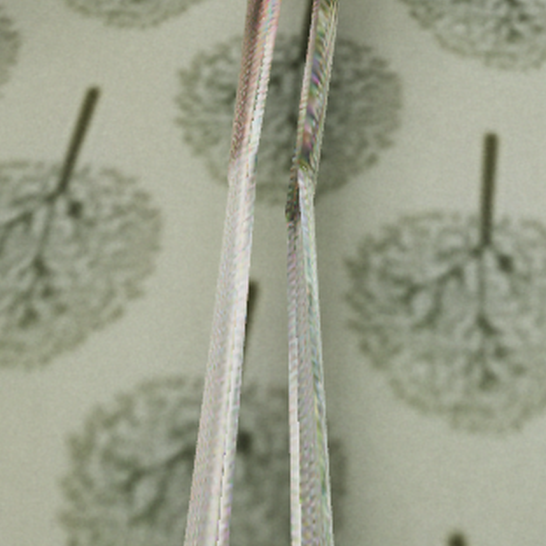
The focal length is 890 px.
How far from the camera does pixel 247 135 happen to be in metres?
0.137

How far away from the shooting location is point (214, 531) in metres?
0.109

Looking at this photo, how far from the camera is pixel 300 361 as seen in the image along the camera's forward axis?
0.441 ft

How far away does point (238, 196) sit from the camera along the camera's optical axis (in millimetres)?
132

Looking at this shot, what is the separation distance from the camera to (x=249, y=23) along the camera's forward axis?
0.502 ft

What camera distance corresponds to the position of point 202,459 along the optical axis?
0.118 m

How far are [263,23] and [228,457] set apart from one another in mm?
73

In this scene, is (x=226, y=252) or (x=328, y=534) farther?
(x=226, y=252)

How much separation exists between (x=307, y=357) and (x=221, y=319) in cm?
1.6

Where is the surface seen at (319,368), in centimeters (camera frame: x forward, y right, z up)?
(12.0, 0.6, -1.3)

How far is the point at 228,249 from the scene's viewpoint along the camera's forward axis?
0.130 m

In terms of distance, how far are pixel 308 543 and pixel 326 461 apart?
0.015 meters

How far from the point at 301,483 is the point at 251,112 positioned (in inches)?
2.24

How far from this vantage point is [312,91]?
0.461 ft

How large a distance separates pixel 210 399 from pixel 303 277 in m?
0.028

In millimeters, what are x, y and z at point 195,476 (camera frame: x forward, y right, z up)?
(120, -10, -28)

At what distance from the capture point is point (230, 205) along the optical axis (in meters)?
0.135

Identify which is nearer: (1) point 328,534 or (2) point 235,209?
(1) point 328,534

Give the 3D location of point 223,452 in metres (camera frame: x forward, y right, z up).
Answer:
(0.113, -0.006, -0.023)

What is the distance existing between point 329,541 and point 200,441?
0.078 ft
